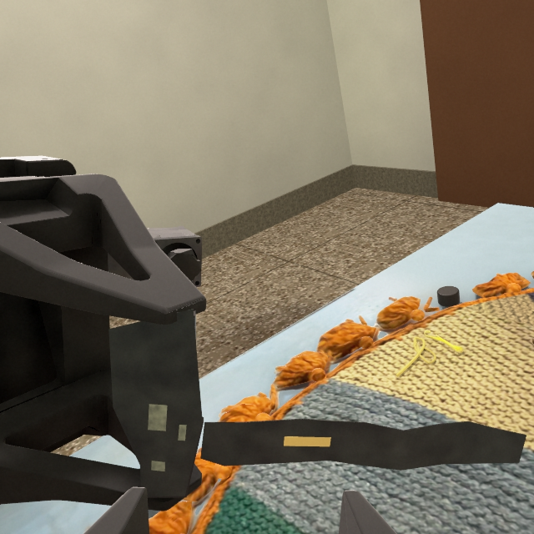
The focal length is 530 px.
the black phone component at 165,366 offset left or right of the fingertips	Left 0.8 in
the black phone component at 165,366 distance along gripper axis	1.2 in
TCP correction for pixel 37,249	Left 2.0 in; up 1.6 in
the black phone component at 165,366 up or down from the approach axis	Up
